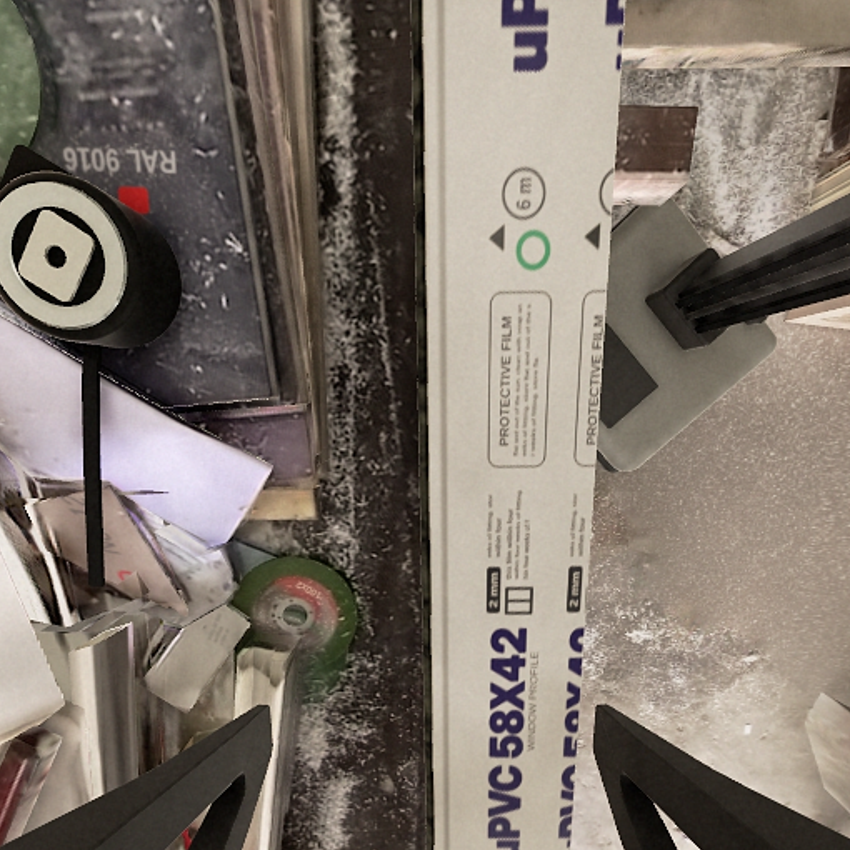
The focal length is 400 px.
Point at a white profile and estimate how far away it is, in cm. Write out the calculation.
Location: (519, 490)
Edge pixels: (420, 478), (595, 478)
Apparent span = 595 − 420 = 175 px
Real span ≈ 5.9 cm
Depth = focal length × real span ÷ apparent span = 400 × 5.9 ÷ 175 = 13.5 cm
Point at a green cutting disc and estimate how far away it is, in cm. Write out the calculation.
Location: (250, 602)
Edge pixels: (240, 583), (351, 637)
Apparent span = √((351 − 240)² + (637 − 583)²) = 123 px
Real span ≈ 8.5 cm
Depth = focal length × real span ÷ apparent span = 400 × 8.5 ÷ 123 = 27.6 cm
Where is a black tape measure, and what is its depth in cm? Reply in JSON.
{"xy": [125, 295], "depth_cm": 14.8}
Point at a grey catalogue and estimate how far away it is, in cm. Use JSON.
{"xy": [244, 65], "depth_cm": 16.7}
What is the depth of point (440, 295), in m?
0.122
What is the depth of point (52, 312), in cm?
14.8
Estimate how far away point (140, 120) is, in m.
0.161
